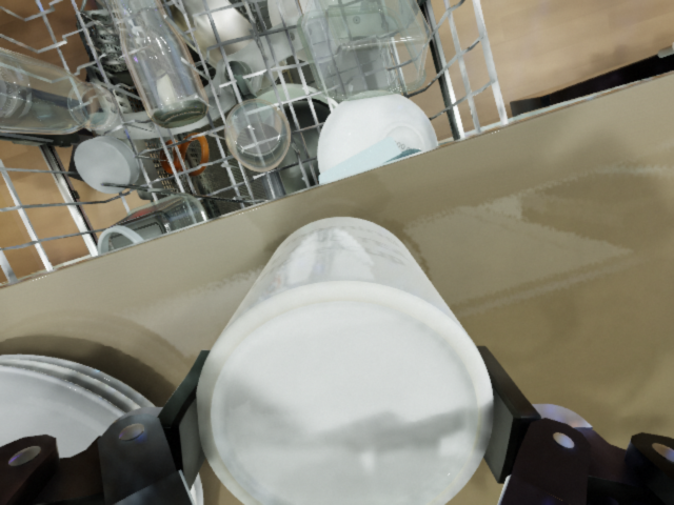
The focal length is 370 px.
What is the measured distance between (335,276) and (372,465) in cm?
5.8

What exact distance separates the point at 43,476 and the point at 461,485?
0.101m

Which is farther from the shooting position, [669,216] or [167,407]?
[669,216]

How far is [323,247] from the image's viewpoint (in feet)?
0.408

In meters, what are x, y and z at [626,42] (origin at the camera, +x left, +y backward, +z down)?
(-0.813, -1.041, -0.591)

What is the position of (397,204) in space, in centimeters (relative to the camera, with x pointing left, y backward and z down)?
(-3.6, -21.9, -2.8)

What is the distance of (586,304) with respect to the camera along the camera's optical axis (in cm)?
23.5

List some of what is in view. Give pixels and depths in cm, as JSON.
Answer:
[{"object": "clear glass bottle", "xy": [60, 100], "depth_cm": 38.2}, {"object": "dishwasher rack", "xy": [244, 63], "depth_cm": 51.7}]

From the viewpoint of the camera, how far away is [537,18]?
1024 millimetres

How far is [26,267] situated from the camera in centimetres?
115.8

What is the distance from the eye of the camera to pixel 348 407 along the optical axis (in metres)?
0.101

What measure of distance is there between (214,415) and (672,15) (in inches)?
59.48

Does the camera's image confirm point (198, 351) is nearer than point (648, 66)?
Yes

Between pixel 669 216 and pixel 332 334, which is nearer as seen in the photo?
pixel 332 334

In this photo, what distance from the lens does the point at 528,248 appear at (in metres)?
0.226

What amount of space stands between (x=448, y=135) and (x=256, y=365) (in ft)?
3.659

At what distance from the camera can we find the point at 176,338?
0.236 metres

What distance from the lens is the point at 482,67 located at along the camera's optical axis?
105.0cm
